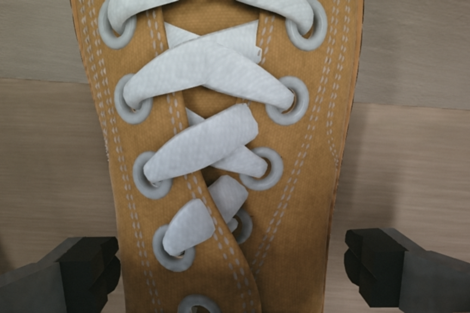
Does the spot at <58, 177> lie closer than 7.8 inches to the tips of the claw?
yes
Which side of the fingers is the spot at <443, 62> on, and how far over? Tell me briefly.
Just about 8.7 inches to the right.
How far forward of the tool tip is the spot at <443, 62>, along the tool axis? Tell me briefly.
The spot at <443, 62> is 7.5 inches ahead.
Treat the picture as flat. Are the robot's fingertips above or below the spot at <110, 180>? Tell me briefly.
In the picture, the robot's fingertips are below the spot at <110, 180>.
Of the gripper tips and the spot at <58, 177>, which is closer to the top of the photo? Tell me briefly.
The spot at <58, 177> is nearer the top of the photo than the gripper tips.
